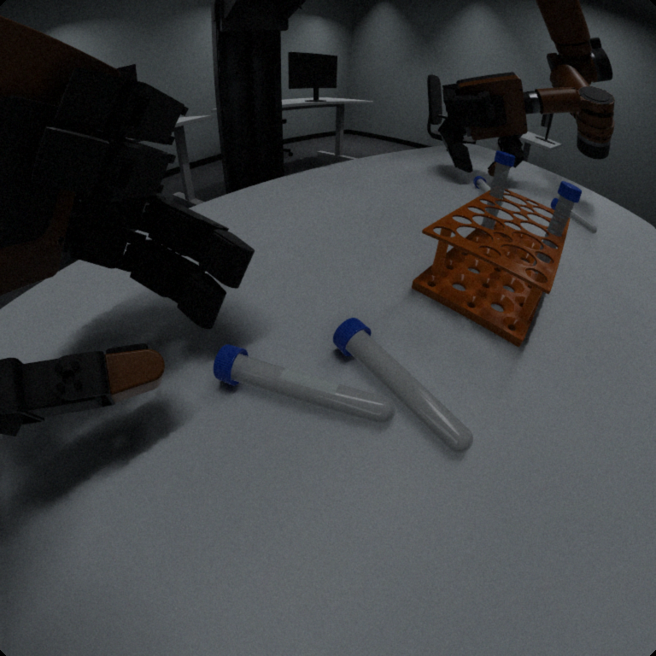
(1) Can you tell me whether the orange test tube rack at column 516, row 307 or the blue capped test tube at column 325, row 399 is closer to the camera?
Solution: blue capped test tube
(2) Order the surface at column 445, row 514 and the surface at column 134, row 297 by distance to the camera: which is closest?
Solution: surface at column 445, row 514
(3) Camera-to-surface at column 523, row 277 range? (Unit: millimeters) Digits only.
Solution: 175
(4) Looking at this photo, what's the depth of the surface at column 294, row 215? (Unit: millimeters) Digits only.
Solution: 347
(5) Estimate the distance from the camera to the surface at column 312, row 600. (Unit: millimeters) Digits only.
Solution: 97
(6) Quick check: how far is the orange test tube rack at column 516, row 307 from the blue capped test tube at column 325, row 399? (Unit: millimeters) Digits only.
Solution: 175
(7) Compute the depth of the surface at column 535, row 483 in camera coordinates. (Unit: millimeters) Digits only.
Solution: 130
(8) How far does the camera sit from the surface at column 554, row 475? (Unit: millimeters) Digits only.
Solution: 131
